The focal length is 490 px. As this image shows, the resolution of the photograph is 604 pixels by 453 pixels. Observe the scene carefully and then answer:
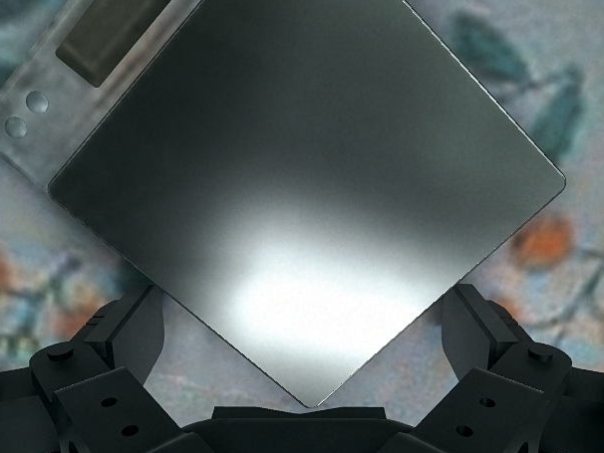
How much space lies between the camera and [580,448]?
0.328 ft

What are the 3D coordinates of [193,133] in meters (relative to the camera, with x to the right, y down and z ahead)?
(-0.027, -0.023, 0.125)

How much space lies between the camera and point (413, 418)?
0.166 metres

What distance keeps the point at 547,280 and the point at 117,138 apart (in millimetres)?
131

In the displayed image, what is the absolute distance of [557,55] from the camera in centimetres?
13.4

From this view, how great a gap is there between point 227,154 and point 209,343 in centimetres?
6.6

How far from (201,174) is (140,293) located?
39 millimetres

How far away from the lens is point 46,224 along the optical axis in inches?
5.89

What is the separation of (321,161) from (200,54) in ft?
0.129

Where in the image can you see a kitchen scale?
[254,170]

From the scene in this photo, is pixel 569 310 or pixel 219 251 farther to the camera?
pixel 569 310

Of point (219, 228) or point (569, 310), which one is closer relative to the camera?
point (219, 228)

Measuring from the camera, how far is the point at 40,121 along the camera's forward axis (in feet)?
0.430

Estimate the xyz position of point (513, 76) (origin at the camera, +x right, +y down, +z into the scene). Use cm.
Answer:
(5.8, -4.2, 13.6)

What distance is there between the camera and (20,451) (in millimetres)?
101

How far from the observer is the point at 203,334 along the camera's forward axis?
0.159 m

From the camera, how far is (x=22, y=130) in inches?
5.16

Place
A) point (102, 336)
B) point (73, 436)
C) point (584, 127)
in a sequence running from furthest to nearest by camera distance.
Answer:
point (584, 127) → point (102, 336) → point (73, 436)
